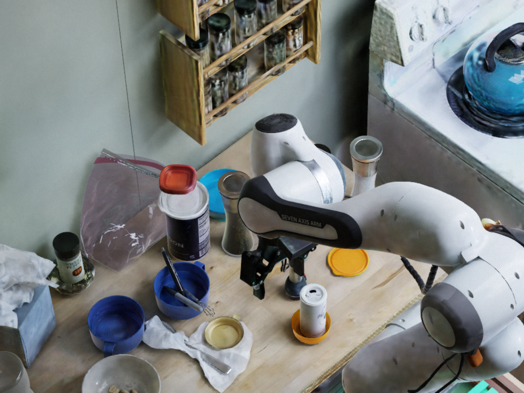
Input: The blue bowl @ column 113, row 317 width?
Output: Looks like 0.11 m.
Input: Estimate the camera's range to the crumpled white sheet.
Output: Maybe 3.00 m.
